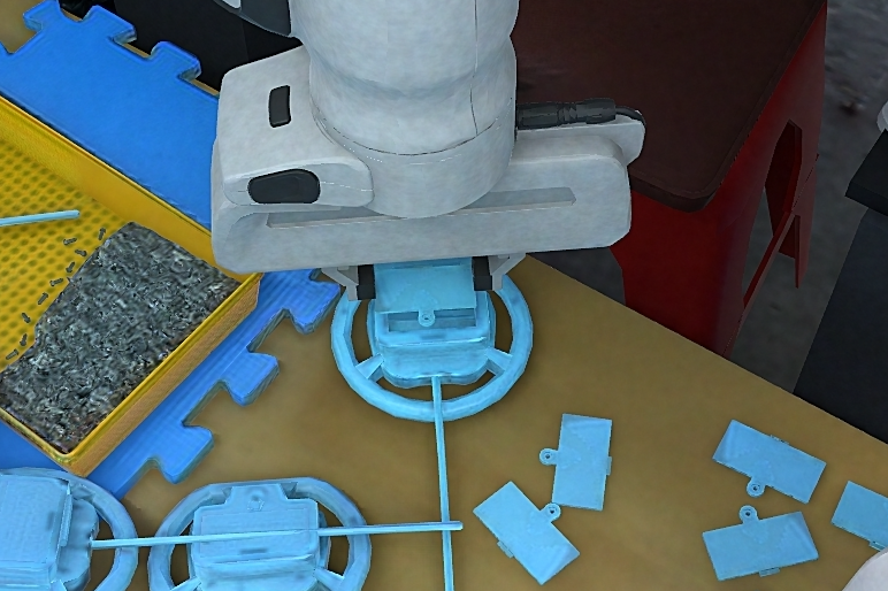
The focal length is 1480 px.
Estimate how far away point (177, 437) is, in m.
0.769
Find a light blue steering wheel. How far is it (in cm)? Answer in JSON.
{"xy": [266, 562], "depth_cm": 69.8}
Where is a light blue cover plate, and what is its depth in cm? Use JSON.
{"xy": [445, 284], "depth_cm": 76.5}
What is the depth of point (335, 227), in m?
0.689
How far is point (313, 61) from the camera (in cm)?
60.7
